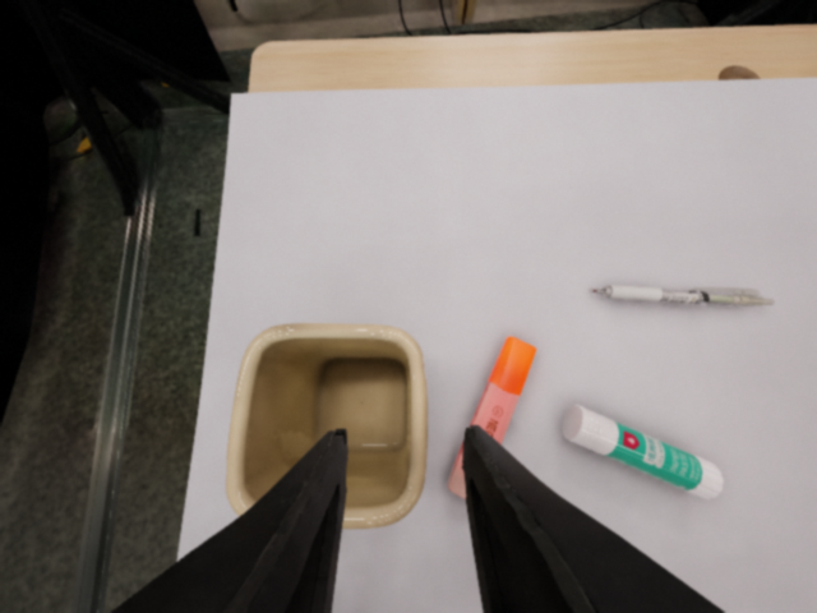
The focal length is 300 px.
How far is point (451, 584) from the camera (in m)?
0.20
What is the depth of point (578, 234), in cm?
26.7
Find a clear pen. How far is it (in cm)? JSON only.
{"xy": [705, 294], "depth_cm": 24.2}
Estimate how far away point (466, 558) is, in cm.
20.7
